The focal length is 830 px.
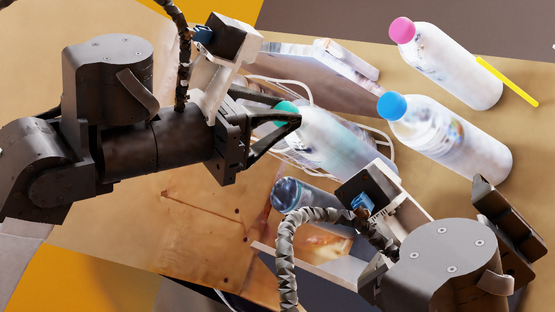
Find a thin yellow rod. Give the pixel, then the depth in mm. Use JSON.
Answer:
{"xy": [490, 69], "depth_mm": 875}

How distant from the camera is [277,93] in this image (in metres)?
1.050

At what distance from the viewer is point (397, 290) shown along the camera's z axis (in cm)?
46.8

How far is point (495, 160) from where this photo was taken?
0.922 meters

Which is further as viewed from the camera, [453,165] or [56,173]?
[453,165]

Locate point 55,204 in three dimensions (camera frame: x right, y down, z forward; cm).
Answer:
(-18.3, 4.0, 68.8)

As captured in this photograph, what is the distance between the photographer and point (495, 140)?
0.938 meters

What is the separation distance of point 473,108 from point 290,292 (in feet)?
2.080

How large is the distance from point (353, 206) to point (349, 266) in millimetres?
476

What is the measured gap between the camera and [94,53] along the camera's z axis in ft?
2.208

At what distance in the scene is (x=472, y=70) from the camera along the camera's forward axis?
93.8 centimetres

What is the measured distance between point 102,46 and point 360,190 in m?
0.259

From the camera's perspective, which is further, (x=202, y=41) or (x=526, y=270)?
(x=202, y=41)

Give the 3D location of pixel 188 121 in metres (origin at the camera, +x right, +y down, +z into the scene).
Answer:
(-0.080, -0.031, 0.743)

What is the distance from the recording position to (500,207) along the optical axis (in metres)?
0.597

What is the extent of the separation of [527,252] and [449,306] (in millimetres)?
162

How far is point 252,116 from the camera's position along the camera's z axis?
0.752 metres

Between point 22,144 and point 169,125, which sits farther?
point 169,125

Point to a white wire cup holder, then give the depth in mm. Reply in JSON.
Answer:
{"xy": [290, 82], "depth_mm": 991}

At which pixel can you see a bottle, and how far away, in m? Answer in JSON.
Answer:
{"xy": [426, 122], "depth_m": 0.830}
